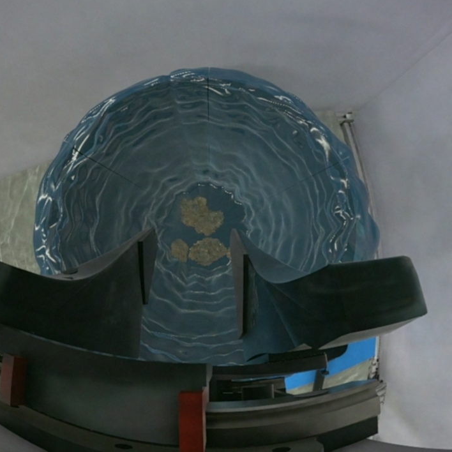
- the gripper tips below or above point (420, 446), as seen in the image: above
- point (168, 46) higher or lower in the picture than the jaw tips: higher
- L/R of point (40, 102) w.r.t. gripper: left
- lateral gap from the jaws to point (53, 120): 9.2 in left
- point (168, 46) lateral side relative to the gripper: left
